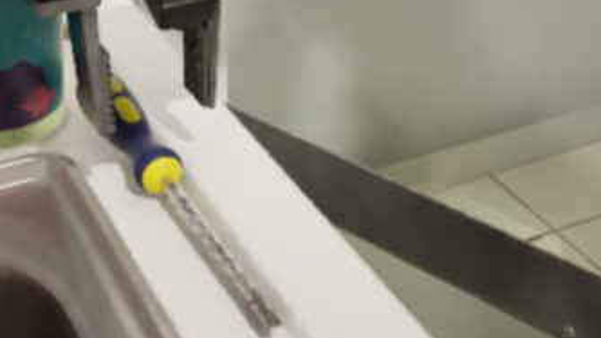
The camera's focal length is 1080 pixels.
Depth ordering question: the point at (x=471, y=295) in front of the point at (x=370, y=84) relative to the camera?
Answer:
Yes
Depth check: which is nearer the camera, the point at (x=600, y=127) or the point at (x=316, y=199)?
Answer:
The point at (x=316, y=199)
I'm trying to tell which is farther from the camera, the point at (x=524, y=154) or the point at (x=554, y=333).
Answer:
The point at (x=524, y=154)
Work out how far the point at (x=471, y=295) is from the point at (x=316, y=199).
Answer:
Around 3.9 inches
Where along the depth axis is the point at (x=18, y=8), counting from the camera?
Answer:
Around 18.6 inches
